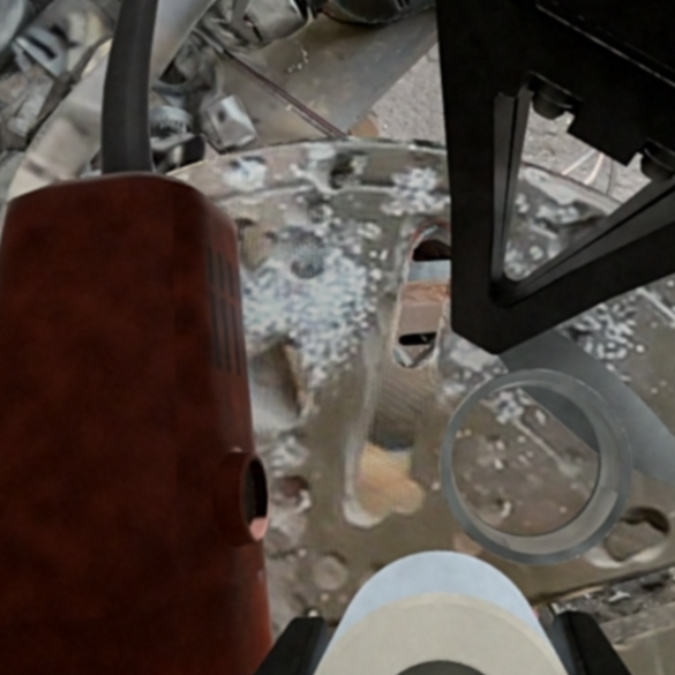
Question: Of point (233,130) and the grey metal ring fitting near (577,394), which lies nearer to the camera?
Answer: The grey metal ring fitting near (577,394)

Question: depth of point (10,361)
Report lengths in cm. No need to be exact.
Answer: 13 cm

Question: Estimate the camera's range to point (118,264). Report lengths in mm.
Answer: 133 mm

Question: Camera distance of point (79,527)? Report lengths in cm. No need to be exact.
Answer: 12 cm

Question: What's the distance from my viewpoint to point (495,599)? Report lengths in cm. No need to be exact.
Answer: 8 cm

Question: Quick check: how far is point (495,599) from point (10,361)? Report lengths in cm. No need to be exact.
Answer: 10 cm

